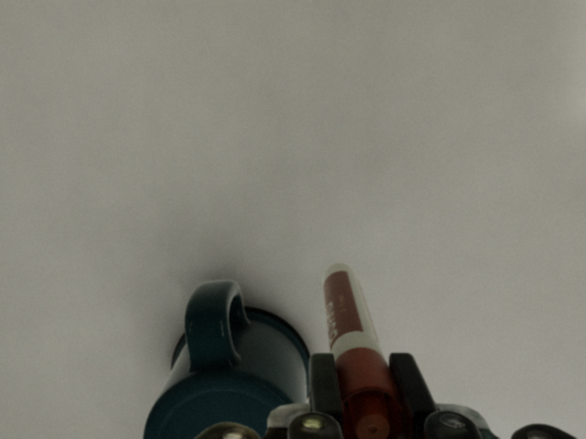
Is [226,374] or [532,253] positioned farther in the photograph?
[532,253]

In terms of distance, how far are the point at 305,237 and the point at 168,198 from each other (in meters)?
0.098

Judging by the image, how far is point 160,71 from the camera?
1.182ft

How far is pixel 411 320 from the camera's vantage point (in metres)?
0.394

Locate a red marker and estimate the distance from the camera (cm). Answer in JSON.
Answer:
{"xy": [347, 315], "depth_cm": 19.9}

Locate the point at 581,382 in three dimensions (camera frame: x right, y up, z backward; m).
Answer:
(0.211, -0.120, -0.402)

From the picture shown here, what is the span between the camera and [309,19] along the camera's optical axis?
13.86 inches

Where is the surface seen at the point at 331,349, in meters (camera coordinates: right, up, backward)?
(0.013, -0.044, -0.185)

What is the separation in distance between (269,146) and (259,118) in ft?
0.065

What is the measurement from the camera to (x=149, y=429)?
310 mm

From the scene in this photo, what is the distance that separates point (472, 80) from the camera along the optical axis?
0.359 m

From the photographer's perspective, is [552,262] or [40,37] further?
[552,262]

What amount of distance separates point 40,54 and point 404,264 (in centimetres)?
28.1

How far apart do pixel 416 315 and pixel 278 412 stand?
0.268 metres

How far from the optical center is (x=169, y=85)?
362 mm

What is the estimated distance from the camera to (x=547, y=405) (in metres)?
0.407

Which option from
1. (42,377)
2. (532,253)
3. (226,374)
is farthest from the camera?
(42,377)

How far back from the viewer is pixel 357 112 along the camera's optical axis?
0.364 m
